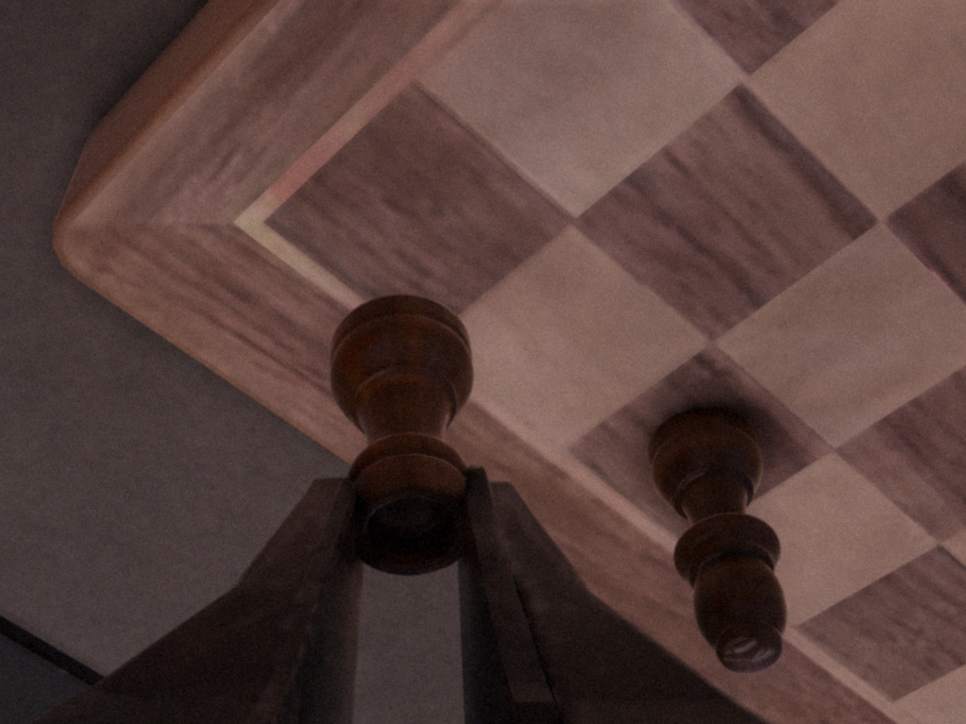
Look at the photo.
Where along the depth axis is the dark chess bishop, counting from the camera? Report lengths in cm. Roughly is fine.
The dark chess bishop sits about 18 cm away.
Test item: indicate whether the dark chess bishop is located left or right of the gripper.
For the dark chess bishop, it's right.
